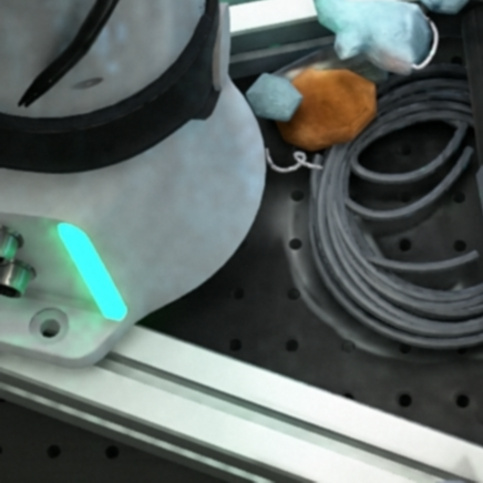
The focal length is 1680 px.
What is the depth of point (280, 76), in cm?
77.7
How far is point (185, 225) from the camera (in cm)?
69.5
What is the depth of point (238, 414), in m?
0.710
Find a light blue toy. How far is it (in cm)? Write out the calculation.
Position in the image: (368, 45)
Opposite edges: (281, 133), (394, 1)
Size in the image = sqrt((394 - 281)**2 + (133 - 1)**2) = 174 px
Real size ~ 8.2 cm
Distance = focal length * real size / size in the image = 1680 * 8.2 / 174 = 79.2 cm
